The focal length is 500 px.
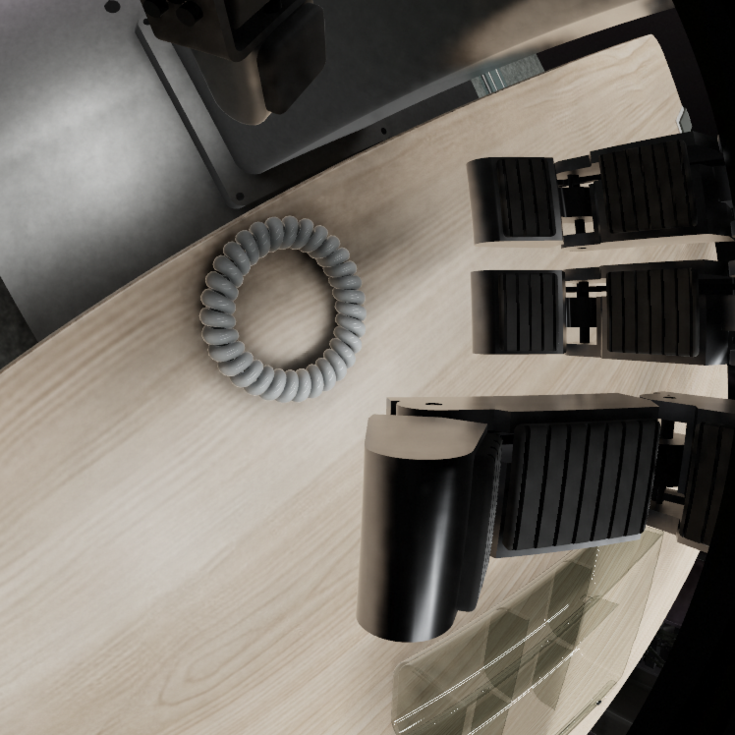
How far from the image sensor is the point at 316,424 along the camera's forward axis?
15.5 centimetres

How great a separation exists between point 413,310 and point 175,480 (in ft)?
0.32

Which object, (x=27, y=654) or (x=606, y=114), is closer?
(x=27, y=654)

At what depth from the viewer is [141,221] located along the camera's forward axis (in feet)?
1.02

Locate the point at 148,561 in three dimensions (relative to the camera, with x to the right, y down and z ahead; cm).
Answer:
(-6.1, 5.7, 12.5)

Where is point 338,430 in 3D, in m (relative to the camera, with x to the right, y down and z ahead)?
(-0.009, 0.021, 0.160)

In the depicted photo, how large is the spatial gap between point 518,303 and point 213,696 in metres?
0.16

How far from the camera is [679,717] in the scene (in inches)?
0.83

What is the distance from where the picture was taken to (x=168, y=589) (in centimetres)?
13.0

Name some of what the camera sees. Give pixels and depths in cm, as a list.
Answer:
- coiled hair tie [254,375]: 12.9 cm
- clear plastic compartment organizer [488,699]: 21.8 cm

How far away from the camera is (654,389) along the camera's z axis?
329 mm

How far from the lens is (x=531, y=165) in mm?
119

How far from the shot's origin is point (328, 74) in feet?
0.72

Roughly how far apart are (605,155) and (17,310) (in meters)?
0.72

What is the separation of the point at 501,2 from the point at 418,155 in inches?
2.67

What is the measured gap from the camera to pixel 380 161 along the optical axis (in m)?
0.16

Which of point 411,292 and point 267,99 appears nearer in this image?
point 267,99

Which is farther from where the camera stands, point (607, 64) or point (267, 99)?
point (607, 64)
